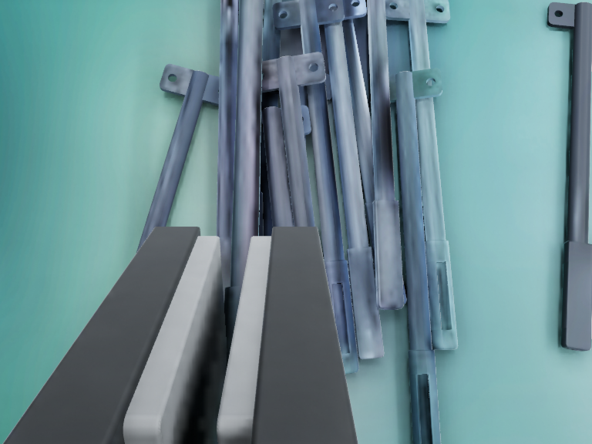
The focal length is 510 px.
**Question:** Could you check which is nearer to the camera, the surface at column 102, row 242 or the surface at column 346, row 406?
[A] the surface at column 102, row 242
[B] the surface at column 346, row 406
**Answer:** B

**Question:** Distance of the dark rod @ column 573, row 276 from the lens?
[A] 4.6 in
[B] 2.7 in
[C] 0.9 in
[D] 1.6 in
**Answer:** A

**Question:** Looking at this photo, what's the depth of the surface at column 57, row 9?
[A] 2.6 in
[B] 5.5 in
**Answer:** B

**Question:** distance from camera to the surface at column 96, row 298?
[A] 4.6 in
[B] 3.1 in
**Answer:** A

